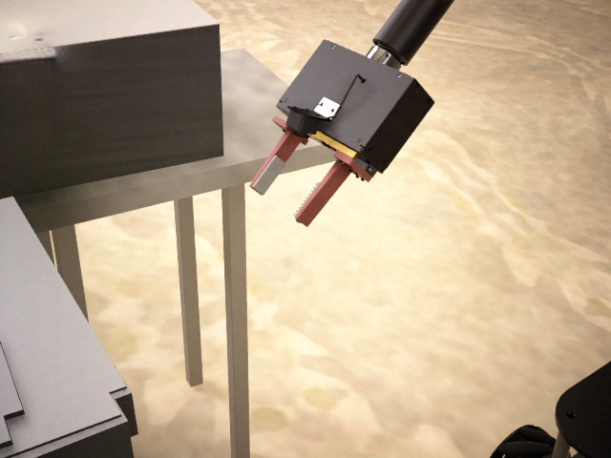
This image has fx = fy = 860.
the grey rectangular block at [66, 139] / the spot at [166, 125] distance - 119 mm.
the spot at [504, 444] or the spot at [164, 122] nearer camera - The spot at [164, 122].
the grey rectangular block at [66, 139] depth - 976 mm.
lens-to-spot at [47, 118] distance - 953 mm.
estimated depth of the spot at [166, 125] - 1024 mm.
